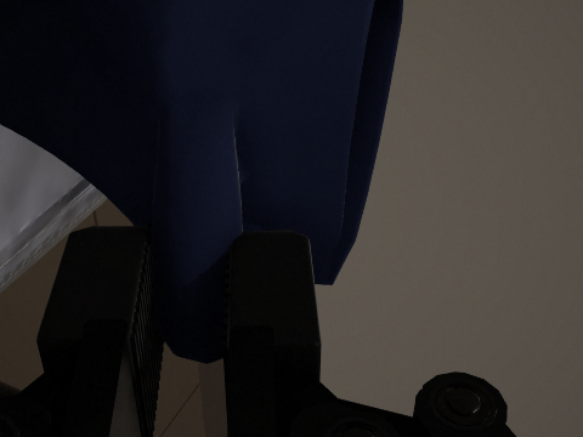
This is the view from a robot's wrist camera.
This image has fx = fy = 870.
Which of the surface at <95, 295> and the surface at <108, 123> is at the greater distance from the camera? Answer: The surface at <108, 123>
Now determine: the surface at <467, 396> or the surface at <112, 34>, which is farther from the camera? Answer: The surface at <112, 34>
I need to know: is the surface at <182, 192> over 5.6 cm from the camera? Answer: Yes
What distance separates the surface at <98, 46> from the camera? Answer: ~10.0 cm
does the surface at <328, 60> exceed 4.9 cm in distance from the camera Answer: Yes
